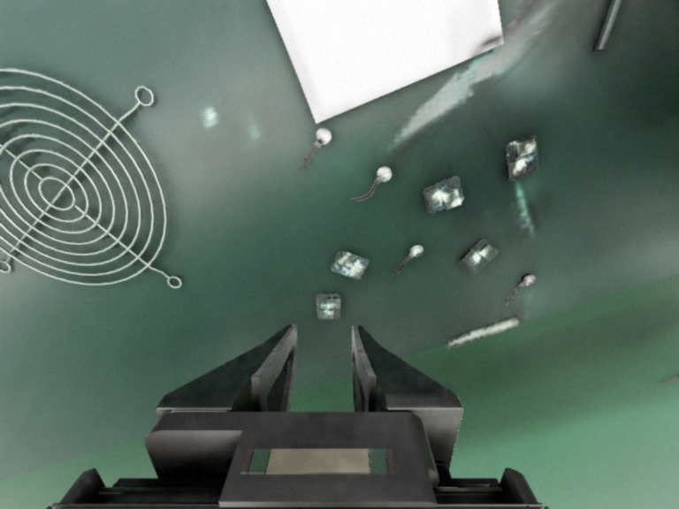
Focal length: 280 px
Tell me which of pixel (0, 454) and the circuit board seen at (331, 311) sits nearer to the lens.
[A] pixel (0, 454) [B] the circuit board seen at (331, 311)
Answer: B
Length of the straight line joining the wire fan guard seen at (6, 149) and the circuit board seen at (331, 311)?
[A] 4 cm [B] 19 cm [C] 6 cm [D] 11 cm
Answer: B
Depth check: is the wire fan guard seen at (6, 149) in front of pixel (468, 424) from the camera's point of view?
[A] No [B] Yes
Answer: B
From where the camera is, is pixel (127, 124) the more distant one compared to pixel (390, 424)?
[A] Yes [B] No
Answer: A
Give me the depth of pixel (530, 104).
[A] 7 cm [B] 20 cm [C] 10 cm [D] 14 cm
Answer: D
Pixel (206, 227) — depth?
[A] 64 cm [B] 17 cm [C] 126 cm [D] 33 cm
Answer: B
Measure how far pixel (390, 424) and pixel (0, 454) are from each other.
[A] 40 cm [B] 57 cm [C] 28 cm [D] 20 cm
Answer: A
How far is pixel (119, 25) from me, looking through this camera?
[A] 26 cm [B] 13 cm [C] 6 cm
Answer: B
